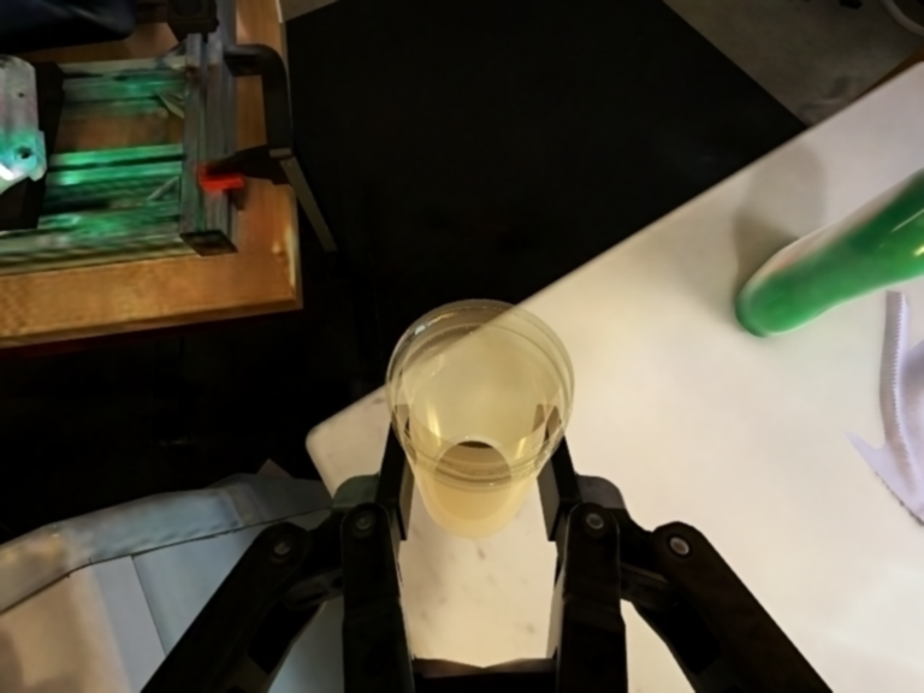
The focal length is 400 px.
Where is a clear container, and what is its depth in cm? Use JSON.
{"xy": [450, 413], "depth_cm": 15.5}
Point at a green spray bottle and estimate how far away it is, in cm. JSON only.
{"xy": [797, 288], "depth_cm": 28.4}
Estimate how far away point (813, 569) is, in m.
0.277
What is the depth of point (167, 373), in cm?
114.4
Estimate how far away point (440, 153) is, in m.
1.553
